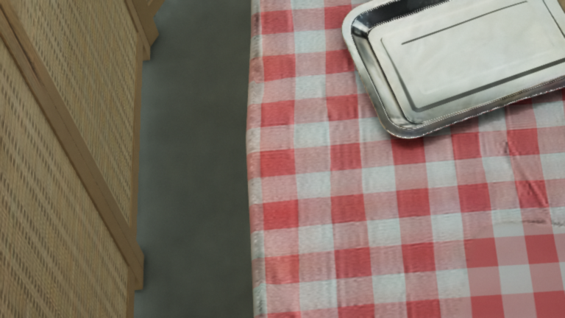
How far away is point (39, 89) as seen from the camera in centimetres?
162.6

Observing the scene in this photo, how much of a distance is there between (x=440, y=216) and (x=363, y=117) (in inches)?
5.57

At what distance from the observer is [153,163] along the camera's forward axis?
221.3 cm

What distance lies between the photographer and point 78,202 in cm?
176.4

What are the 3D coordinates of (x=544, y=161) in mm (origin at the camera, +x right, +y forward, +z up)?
(254, 1257, -2)

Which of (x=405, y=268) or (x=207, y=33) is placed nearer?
(x=405, y=268)

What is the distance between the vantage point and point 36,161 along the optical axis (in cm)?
159.3

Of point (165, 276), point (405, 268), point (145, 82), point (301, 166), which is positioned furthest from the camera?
point (145, 82)

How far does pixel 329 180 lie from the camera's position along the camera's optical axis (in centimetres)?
128.2

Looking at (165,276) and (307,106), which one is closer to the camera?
(307,106)

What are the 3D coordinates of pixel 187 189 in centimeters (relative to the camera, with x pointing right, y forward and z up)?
(-16.0, 217.2, -5.1)

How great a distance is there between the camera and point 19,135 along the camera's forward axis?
153.7cm

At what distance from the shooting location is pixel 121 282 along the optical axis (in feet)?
6.41

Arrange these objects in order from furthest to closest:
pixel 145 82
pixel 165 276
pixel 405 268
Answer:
1. pixel 145 82
2. pixel 165 276
3. pixel 405 268

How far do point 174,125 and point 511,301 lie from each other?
1.16 m

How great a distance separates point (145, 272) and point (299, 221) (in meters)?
0.88

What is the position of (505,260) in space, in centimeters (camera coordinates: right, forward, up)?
(20.8, 120.5, -9.4)

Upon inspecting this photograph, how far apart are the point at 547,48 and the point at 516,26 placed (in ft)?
0.14

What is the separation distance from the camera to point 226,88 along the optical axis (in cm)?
227.7

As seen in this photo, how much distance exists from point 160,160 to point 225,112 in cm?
14.3

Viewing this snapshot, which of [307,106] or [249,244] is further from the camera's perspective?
[249,244]

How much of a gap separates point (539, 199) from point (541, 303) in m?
0.11

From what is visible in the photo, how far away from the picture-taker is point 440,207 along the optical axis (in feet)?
4.09
